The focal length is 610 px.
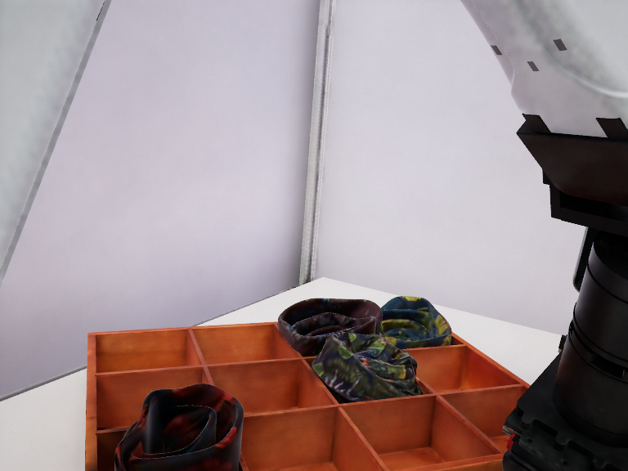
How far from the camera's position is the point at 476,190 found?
831mm

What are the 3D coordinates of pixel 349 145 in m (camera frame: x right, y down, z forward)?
(0.054, -0.137, 0.926)

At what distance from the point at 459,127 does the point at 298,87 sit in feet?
0.782

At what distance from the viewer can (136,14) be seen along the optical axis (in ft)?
2.048

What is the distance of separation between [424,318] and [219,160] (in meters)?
0.329

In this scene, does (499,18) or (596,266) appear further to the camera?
(596,266)

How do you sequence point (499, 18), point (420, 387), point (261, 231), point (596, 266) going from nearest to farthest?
point (499, 18) → point (596, 266) → point (420, 387) → point (261, 231)

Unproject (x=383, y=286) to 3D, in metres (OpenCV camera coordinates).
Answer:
(0.107, 0.079, 0.930)

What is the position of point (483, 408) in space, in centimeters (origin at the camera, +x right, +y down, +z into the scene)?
(13.7, 14.0, 49.0)

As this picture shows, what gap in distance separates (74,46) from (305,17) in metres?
0.768

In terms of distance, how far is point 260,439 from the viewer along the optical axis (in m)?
0.425

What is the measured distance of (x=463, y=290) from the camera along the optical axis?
33.98 inches

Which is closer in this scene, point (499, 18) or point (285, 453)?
point (499, 18)

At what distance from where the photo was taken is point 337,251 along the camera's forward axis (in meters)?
0.966

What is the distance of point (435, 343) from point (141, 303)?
34.1 centimetres

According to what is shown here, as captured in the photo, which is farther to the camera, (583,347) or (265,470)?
(265,470)

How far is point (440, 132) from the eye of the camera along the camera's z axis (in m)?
0.846

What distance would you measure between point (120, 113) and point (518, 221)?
517mm

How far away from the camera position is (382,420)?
458 mm

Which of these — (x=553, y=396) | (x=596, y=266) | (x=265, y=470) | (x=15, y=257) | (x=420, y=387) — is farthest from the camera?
(x=15, y=257)

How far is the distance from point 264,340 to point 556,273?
1.371 feet

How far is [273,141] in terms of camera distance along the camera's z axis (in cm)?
85.4

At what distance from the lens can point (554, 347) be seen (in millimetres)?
725
